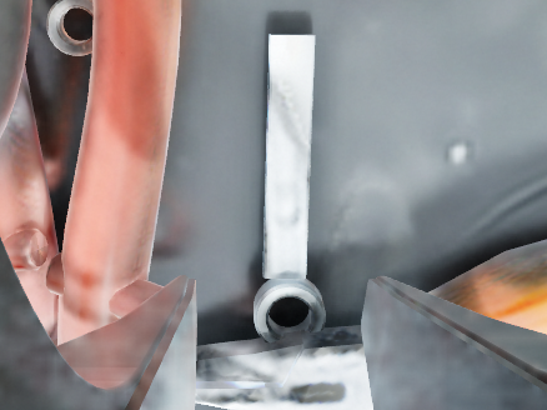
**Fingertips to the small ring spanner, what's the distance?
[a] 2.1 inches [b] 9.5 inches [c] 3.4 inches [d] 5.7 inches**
[a]

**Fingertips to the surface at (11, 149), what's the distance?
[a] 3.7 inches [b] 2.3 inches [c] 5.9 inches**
[b]

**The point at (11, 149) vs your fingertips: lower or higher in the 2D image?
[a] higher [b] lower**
[a]

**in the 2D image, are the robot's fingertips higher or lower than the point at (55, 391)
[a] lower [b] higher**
[b]

